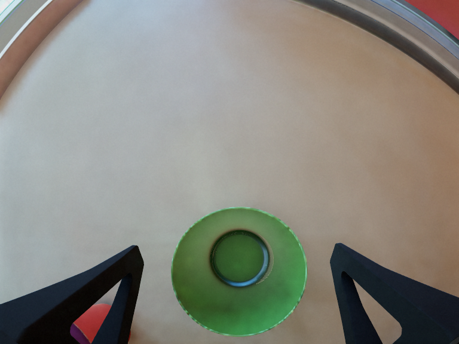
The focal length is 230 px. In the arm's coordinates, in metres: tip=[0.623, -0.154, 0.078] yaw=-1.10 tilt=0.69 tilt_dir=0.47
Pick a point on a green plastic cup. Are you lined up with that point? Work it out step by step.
Green plastic cup: at (231, 267)
Spot straight below the gripper: (237, 246)
Error right in the image ≈ -0.006 m
Error up in the image ≈ -0.020 m
Image right, in the arm's axes = (cos(yaw), sin(yaw)) = (cos(-1.10), sin(-1.10)) = (0.454, -0.891)
Image up, in the arm's axes = (-sin(yaw), cos(yaw)) = (0.891, 0.454)
Move = error right × image right + error up × image up = -0.006 × (0.454, -0.891) + (-0.020) × (0.891, 0.454) = (-0.021, -0.004) m
New position = tip + move = (0.623, -0.154) + (-0.021, -0.004) = (0.602, -0.158) m
Distance to move = √((-0.021)² + (-0.004)²) = 0.021 m
Lined up (within 0.02 m)? 0.021 ≥ 0.02, so no
